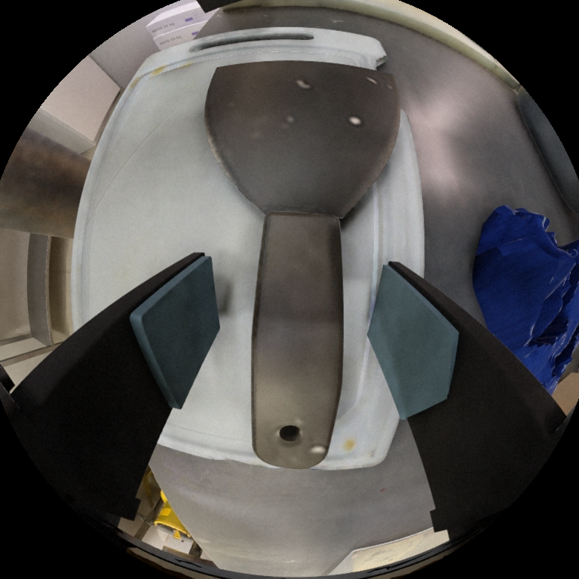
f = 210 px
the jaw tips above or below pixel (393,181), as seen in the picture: below
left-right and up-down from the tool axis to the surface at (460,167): 101 millimeters right, then 64 millimeters up
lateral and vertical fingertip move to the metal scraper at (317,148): 8 millimeters right, then 53 millimeters up
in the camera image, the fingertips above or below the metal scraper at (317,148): below
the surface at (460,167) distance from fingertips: 129 millimeters
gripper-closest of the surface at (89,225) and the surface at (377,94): the surface at (377,94)
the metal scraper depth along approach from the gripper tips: 23 millimeters
